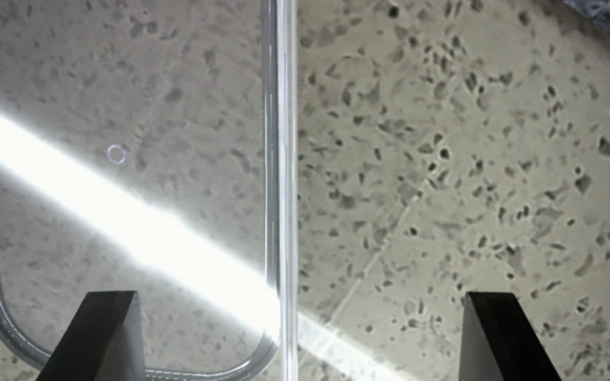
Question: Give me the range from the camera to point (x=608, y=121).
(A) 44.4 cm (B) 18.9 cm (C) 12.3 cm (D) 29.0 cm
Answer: B

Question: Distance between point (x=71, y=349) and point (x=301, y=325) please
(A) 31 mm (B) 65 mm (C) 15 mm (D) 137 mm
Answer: D

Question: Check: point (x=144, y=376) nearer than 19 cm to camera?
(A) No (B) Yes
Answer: B

